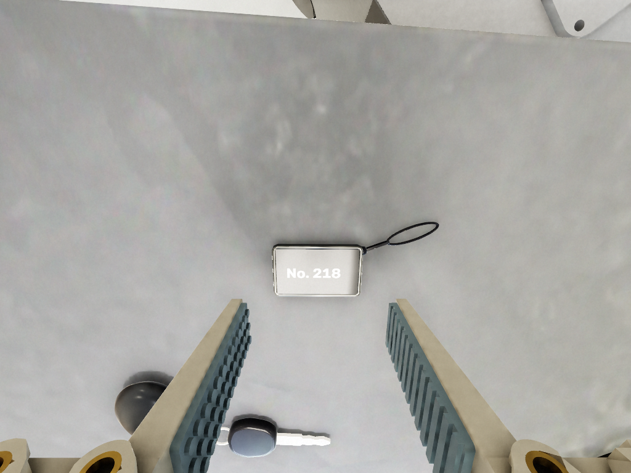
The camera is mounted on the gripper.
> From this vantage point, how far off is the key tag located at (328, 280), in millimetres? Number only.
139
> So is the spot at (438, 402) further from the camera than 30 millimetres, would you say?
yep
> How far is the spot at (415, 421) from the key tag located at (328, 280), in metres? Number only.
0.073
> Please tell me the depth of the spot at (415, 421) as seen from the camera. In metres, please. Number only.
0.076
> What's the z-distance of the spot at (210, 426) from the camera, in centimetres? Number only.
6.5
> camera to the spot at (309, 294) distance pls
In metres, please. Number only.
0.141
